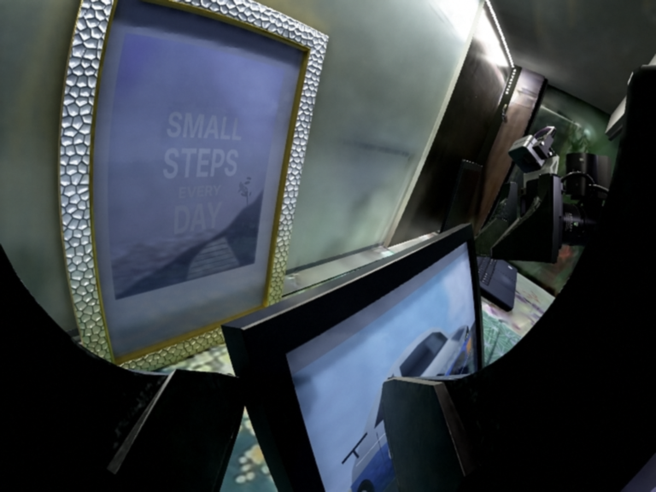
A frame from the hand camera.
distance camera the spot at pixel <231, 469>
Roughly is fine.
21 cm
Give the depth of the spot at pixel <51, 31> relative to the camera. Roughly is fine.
12 cm
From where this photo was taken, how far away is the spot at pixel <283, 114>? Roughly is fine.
30 cm
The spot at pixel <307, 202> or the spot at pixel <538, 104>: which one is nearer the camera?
the spot at pixel <307, 202>
